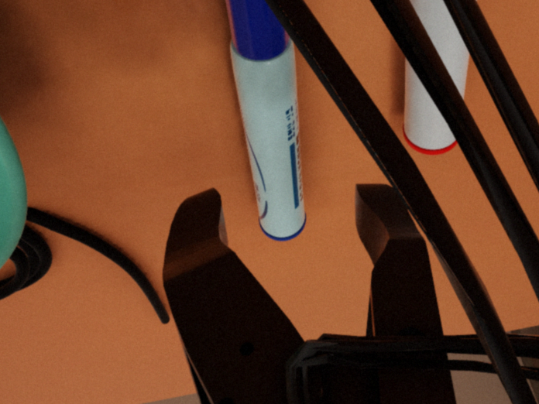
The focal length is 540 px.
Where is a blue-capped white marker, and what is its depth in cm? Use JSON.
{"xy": [266, 82], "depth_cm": 14.0}
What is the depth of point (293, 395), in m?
0.065
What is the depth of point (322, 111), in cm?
18.1
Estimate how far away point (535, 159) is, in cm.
2.5
